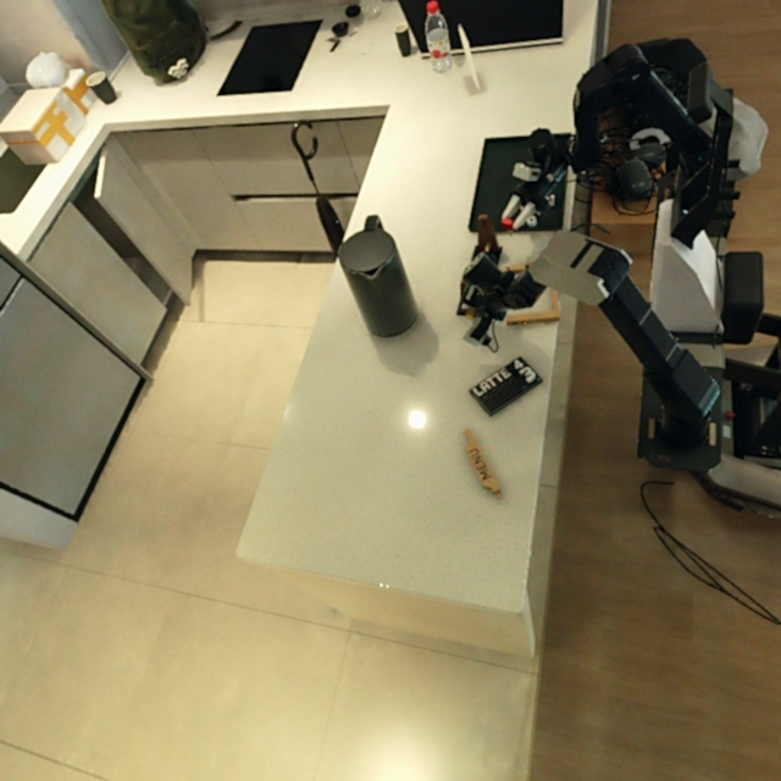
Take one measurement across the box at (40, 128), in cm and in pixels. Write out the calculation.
Actual size ~ 28.5 cm
Edge pixels: (18, 157), (67, 96)
Size in the image = sqrt((67 - 18)**2 + (157 - 96)**2) = 78 px
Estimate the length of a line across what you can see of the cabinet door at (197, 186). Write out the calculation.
Actual size ~ 63.3 cm
Edge pixels: (157, 129), (241, 248)
Size in the image = sqrt((241 - 157)**2 + (248 - 129)**2) = 146 px
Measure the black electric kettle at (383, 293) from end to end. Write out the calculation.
Actual size ~ 25.2 cm
Edge pixels: (358, 230), (399, 331)
Size in the image = sqrt((399 - 358)**2 + (331 - 230)**2) = 109 px
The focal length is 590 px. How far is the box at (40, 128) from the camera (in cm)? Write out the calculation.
Depth = focal length * actual size / size in the image = 590 * 28.5 / 78 = 215.6 cm
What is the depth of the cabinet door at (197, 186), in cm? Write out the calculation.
Depth = focal length * actual size / size in the image = 590 * 63.3 / 146 = 255.8 cm
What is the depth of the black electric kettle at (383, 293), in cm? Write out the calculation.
Depth = focal length * actual size / size in the image = 590 * 25.2 / 109 = 136.4 cm
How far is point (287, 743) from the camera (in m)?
1.782
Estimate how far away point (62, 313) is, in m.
2.175
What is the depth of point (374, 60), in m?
2.029
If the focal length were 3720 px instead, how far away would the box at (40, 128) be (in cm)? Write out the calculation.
Depth = focal length * actual size / size in the image = 3720 * 28.5 / 78 = 1359.2 cm
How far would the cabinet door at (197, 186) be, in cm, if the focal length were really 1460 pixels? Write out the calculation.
Depth = focal length * actual size / size in the image = 1460 * 63.3 / 146 = 633.0 cm
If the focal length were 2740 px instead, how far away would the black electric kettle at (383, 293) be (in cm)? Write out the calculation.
Depth = focal length * actual size / size in the image = 2740 * 25.2 / 109 = 633.5 cm
